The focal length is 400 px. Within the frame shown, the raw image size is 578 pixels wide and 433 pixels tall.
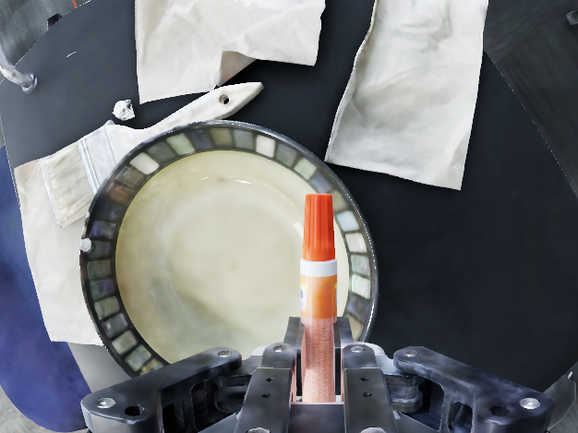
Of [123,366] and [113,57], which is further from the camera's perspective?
[113,57]

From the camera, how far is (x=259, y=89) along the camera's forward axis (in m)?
0.285

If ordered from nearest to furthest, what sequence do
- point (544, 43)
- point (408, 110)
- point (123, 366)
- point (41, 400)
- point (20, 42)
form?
point (123, 366)
point (408, 110)
point (41, 400)
point (544, 43)
point (20, 42)

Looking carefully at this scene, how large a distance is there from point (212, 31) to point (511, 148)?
0.250 meters

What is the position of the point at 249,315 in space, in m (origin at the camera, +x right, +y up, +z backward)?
(-0.030, -0.075, -0.299)

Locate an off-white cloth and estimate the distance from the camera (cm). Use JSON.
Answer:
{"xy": [403, 89], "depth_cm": 28.0}

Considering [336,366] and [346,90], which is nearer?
[336,366]

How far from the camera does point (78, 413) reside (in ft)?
2.018

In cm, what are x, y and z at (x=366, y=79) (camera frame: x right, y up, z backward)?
(5.6, 10.0, -28.0)

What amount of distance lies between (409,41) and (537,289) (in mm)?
229

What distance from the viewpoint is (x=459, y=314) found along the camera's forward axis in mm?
296

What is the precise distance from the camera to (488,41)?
93.3 centimetres

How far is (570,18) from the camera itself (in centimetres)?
87.4

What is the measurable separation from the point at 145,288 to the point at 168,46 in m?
0.188

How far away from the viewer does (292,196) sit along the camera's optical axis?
277 millimetres

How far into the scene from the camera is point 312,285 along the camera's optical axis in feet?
0.545

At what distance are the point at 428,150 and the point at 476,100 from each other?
0.059 m

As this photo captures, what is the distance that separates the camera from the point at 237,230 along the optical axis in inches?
11.57
